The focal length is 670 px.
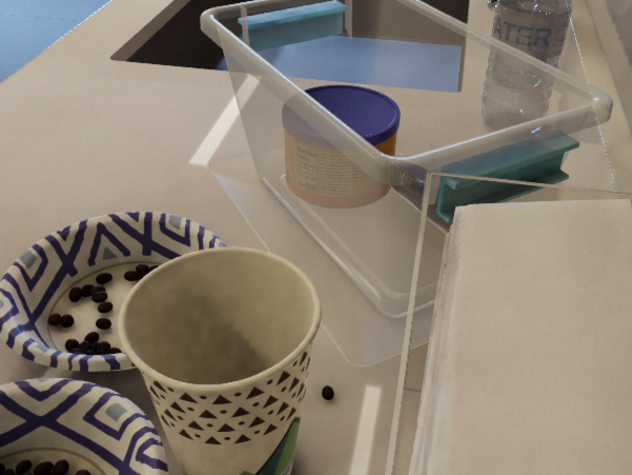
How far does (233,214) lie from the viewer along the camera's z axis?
54.8cm

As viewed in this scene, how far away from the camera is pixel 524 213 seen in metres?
0.286

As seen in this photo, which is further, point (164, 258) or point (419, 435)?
point (164, 258)

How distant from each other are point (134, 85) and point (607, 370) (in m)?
0.632

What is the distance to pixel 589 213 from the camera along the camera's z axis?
0.907 feet

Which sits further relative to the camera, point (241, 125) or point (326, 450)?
point (241, 125)

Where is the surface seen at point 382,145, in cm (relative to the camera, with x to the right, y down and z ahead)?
(5.2, -7.2, 52.9)

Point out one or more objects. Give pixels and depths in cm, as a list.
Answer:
- paper cup [228, 444]: 29.8 cm

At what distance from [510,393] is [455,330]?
0.034m

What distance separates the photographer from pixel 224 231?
1.739 ft

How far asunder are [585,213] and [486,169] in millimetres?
93

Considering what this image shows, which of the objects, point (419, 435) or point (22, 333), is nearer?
point (419, 435)

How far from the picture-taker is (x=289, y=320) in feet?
1.102

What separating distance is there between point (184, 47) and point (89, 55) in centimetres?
24.3

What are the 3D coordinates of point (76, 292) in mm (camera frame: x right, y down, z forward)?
(-163, 37, 462)

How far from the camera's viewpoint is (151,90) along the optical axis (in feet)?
2.383

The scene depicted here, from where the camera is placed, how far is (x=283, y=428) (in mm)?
309

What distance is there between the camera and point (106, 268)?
48.5 cm
